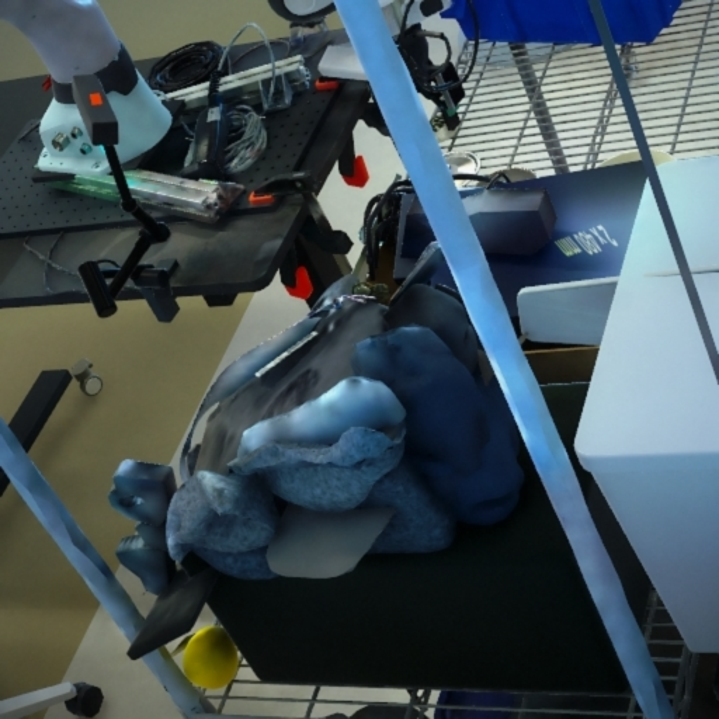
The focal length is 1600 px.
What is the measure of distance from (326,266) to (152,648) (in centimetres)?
103.0

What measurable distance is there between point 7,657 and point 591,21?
1.544 metres

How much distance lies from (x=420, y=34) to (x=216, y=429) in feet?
2.677

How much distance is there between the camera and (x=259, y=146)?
2.316 meters

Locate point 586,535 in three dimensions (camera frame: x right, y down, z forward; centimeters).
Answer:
(17.7, 13.8, 125.0)

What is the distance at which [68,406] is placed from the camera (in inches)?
134.21

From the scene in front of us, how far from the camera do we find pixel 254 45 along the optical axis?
2.609 meters

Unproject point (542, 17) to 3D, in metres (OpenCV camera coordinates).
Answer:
(0.263, -0.491, 2.299)

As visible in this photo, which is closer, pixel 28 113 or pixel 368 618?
pixel 368 618

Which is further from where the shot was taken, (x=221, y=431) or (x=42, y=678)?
(x=42, y=678)

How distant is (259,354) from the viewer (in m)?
1.532

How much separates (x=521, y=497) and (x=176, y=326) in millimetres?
2153

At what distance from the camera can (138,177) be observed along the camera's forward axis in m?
2.327

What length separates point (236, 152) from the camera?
7.612 feet

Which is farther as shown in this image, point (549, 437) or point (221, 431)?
point (221, 431)

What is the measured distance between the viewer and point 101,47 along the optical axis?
2.288 m

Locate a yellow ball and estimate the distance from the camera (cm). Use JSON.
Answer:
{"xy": [216, 670], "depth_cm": 160.0}

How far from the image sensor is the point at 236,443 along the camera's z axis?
1433 millimetres
